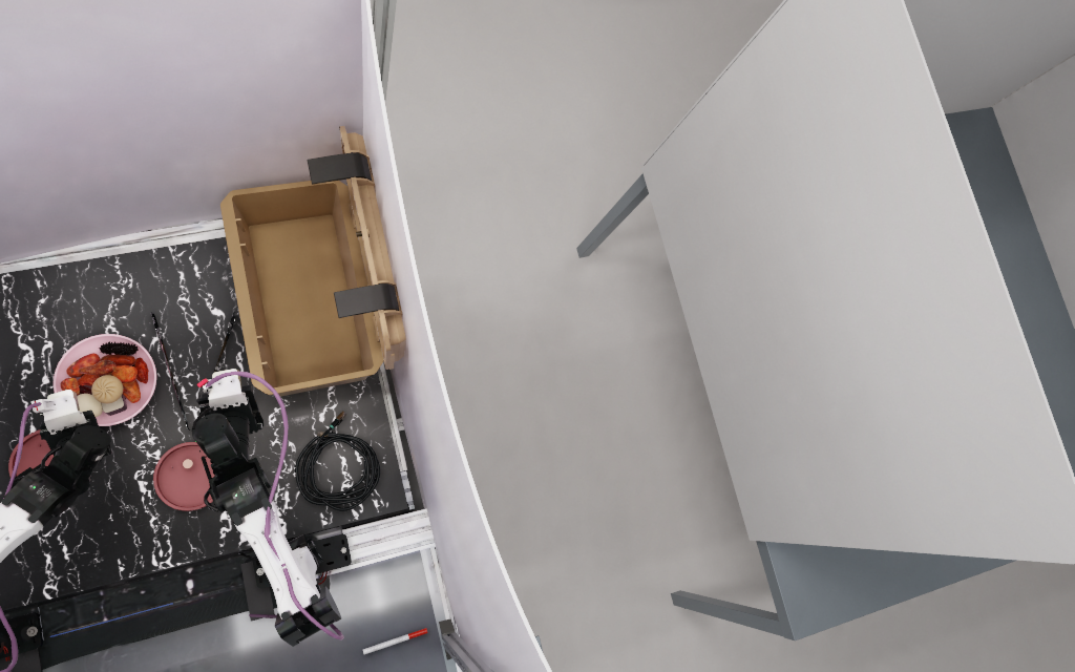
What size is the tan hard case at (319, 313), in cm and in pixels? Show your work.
Physical size ≈ 45.9 cm
Edge pixels: (294, 182), (334, 385)
Size in the image = √((334 − 294)² + (385 − 182)²) = 207 px
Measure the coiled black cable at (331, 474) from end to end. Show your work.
Physical size ≈ 18.1 cm
Edge pixels: (304, 498), (368, 443)
Size in the image = √((368 − 304)² + (498 − 443)²) = 84 px
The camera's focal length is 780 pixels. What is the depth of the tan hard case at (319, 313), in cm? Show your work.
Distance from the camera = focal length × physical size ÷ size in the image = 780 × 45.9 ÷ 207 = 173.0 cm
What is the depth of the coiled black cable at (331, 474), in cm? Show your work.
Distance from the camera = focal length × physical size ÷ size in the image = 780 × 18.1 ÷ 84 = 168.1 cm
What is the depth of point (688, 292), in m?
2.080
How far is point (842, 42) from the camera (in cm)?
135.8
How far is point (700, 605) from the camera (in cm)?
243.7
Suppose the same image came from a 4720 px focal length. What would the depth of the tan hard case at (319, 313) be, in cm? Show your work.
Distance from the camera = focal length × physical size ÷ size in the image = 4720 × 45.9 ÷ 207 = 1046.6 cm
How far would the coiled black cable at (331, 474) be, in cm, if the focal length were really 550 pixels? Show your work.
Distance from the camera = focal length × physical size ÷ size in the image = 550 × 18.1 ÷ 84 = 118.5 cm
